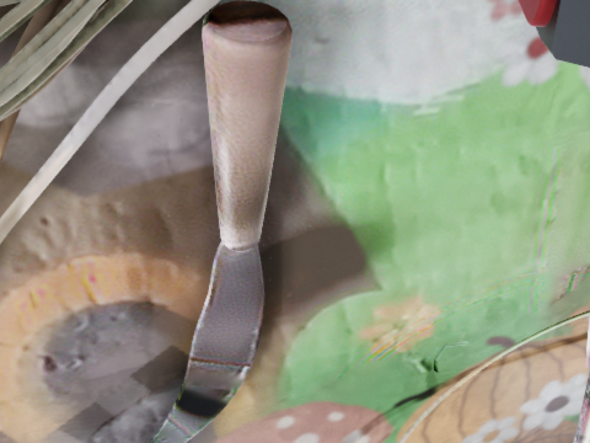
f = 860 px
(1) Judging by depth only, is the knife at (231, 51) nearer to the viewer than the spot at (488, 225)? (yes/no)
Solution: Yes.
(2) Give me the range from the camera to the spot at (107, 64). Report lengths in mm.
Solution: 266
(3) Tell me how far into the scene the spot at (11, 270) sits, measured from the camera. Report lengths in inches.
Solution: 12.0
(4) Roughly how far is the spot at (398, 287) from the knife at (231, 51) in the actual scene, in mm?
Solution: 161
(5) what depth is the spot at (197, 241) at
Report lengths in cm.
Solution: 32.1
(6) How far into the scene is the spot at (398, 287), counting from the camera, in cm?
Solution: 37.2
